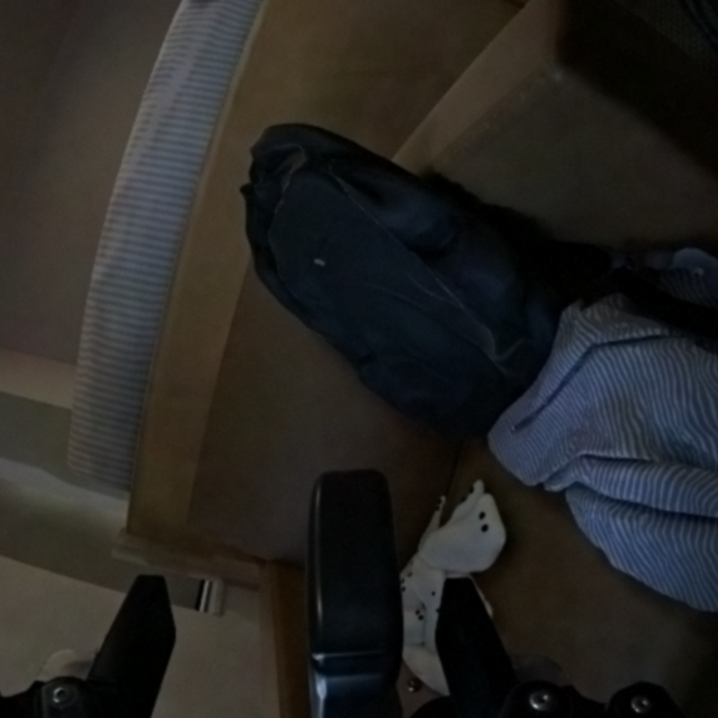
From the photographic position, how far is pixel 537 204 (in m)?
0.430

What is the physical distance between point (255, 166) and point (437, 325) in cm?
31.4

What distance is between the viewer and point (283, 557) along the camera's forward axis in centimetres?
77.3

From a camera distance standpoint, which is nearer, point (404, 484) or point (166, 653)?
point (166, 653)

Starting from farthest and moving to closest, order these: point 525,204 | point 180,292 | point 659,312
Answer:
point 180,292 > point 525,204 > point 659,312

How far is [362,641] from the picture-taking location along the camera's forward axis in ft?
0.227

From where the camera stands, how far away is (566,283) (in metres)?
0.610

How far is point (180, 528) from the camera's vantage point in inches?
38.75

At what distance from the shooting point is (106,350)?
0.916 metres

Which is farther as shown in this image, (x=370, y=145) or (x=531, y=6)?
(x=370, y=145)

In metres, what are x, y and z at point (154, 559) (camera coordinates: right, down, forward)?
(-0.453, 0.436, 0.934)

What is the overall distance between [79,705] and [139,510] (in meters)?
1.049

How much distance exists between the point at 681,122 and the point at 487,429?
453 millimetres

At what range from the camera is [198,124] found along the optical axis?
0.884 metres

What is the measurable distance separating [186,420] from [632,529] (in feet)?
2.820

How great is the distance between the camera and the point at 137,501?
3.146 ft

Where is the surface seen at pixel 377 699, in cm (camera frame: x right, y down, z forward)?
(0.5, 5.9, 7.0)
